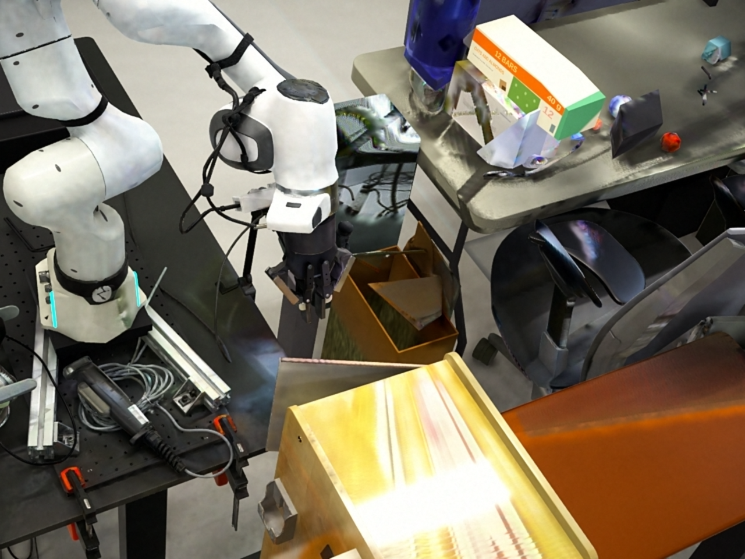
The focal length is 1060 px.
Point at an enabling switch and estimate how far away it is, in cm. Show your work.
Pixel: (126, 414)
Edge pixels: (72, 363), (180, 473)
Size in the image = √((180 - 72)² + (473 - 363)²) = 154 px
True size ≈ 25.8 cm
Depth = focal length × true size / size in the image = 1060 × 25.8 / 154 = 177.6 cm
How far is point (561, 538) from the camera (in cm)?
143.7
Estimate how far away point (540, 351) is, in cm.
236.1
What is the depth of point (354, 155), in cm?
229.1
